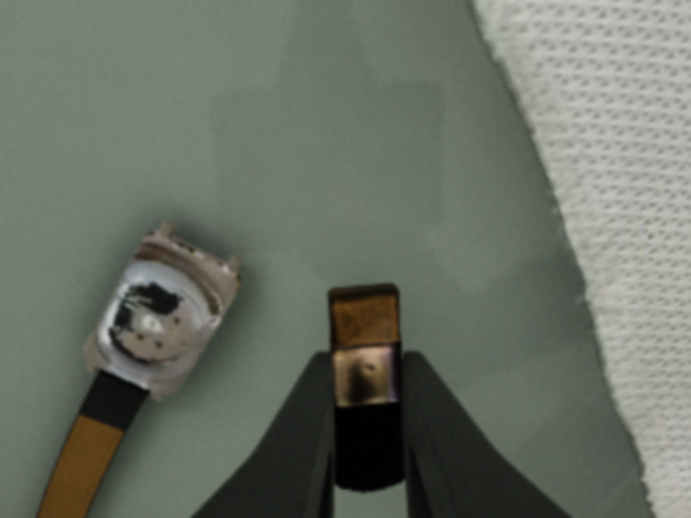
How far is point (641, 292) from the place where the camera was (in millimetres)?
149

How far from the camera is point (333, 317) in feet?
0.330

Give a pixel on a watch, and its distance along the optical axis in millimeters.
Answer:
(155, 339), 141 millimeters

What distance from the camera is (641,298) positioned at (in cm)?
14.9

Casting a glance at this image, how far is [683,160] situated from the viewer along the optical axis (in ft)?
0.439

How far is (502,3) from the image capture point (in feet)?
0.385
